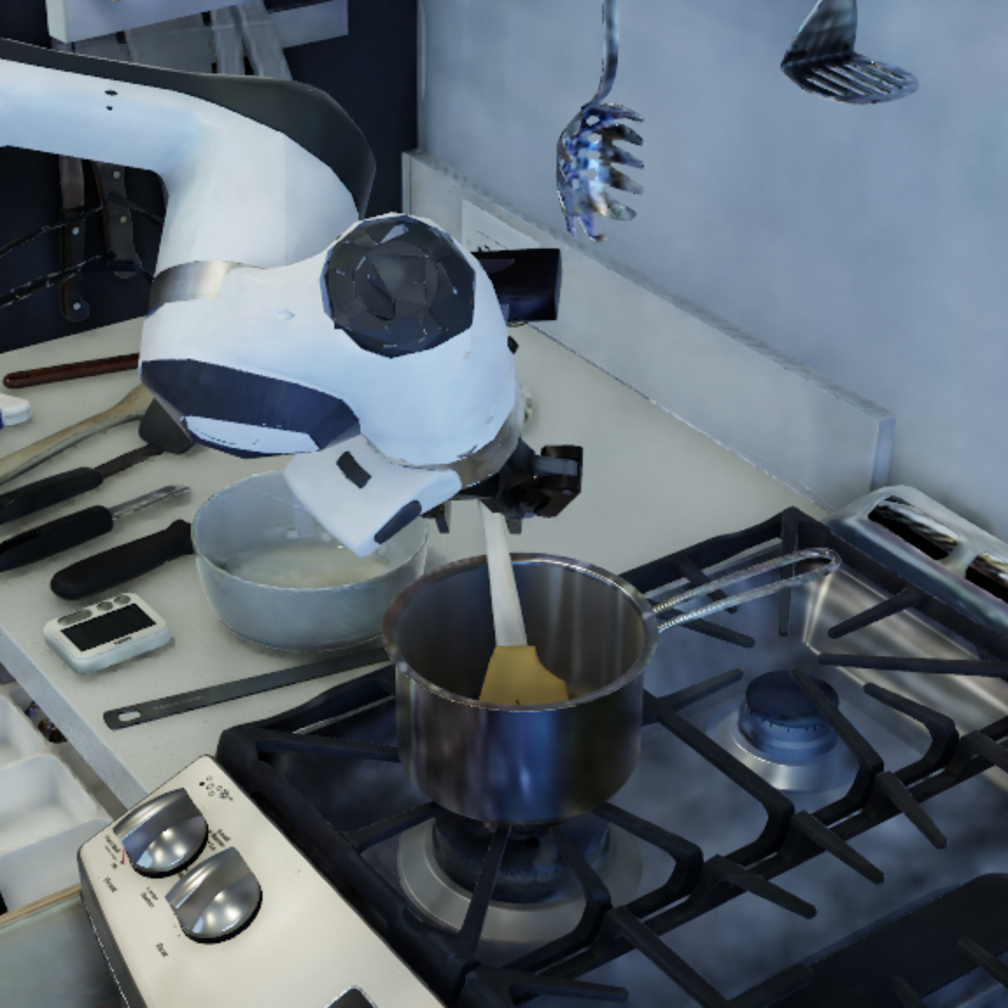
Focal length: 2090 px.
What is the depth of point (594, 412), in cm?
184.7
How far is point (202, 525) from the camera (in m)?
1.56
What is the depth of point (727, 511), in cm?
170.1
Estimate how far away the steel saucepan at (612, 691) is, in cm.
134.4
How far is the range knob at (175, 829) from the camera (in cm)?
129.4
